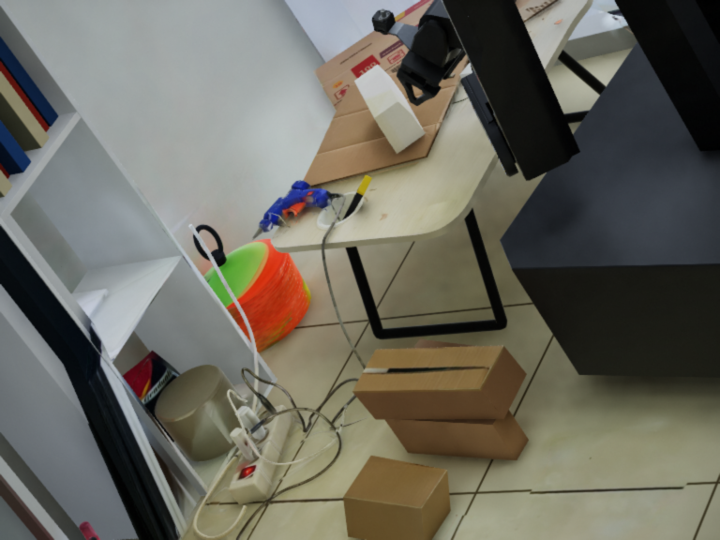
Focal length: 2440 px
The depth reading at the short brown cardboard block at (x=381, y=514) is 3.5 m.
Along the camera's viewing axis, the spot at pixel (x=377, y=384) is 3.5 m out.
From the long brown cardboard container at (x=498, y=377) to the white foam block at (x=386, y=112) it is 0.6 m.
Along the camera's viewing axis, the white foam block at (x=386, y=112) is 3.8 m out.
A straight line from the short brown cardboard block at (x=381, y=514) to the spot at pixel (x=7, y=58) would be 0.9 m long.
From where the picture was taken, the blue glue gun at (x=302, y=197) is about 3.8 m away.
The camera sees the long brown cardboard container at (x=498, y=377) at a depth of 3.4 m.
